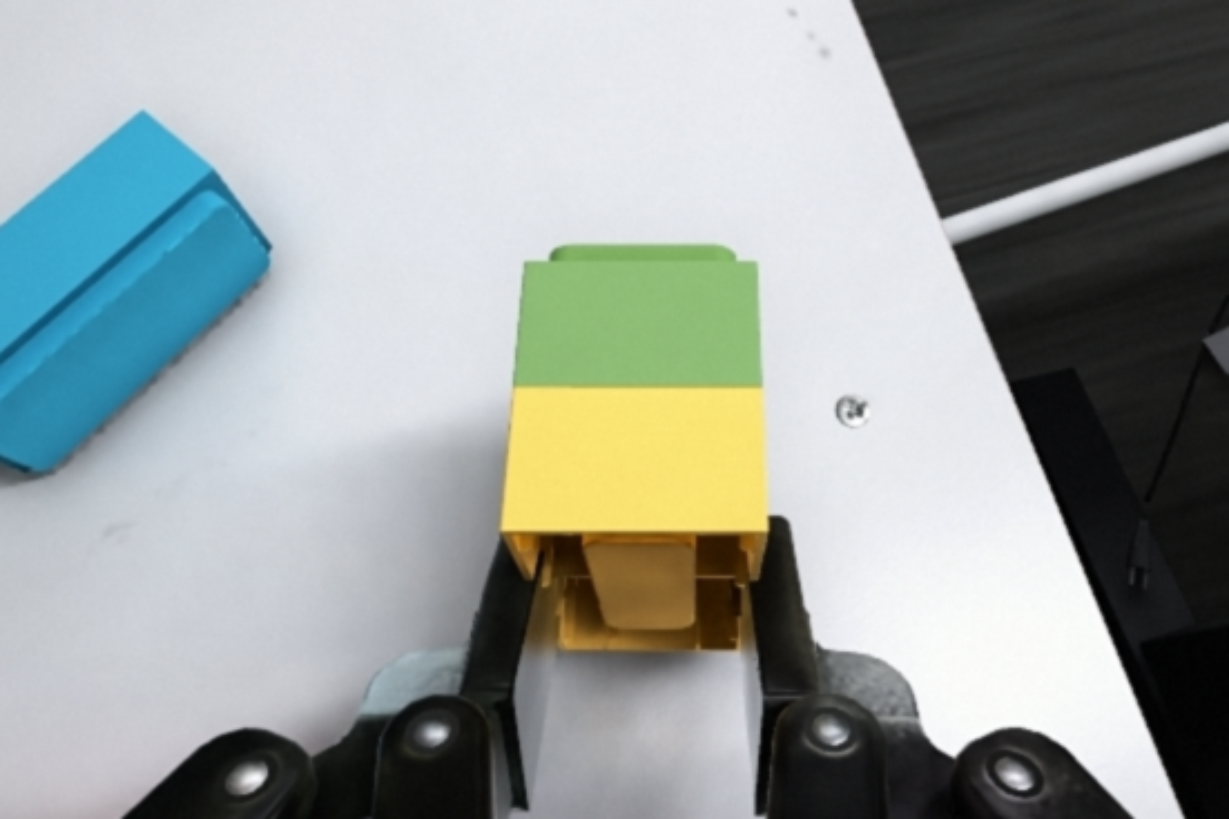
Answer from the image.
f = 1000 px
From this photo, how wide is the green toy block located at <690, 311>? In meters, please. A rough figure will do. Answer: I'd say 0.03 m.
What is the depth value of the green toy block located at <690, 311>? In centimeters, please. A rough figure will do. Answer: It's about 13 cm away.
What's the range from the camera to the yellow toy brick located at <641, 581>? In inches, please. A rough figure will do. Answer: Approximately 6 in.
